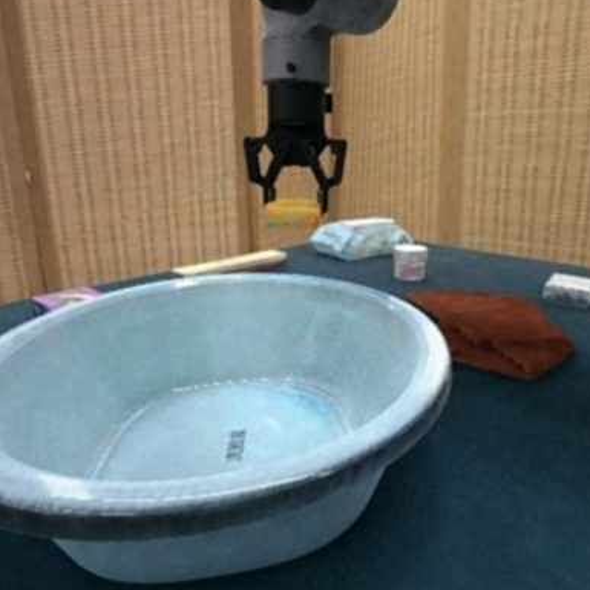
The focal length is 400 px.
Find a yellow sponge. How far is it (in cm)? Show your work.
Pixel: (281, 215)
Endpoints: (265, 213), (319, 213)
Size in the image = 319 - 265 = 54 px
Actual size: about 6.9 cm
Depth = focal length * actual size / size in the image = 400 * 6.9 / 54 = 51.1 cm
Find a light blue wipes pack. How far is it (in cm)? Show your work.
Pixel: (368, 238)
Endpoints: (314, 245), (403, 231)
Size in the image = sqrt((403 - 314)^2 + (245 - 231)^2) = 90 px
Actual size: about 18.7 cm
Depth = focal length * actual size / size in the image = 400 * 18.7 / 90 = 83.1 cm
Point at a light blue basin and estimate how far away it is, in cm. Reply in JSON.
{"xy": [253, 417], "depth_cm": 29.1}
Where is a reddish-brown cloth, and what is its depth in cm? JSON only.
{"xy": [486, 342], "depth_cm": 39.6}
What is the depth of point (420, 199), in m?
1.302
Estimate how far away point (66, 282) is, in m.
1.036
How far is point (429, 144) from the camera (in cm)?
125.0
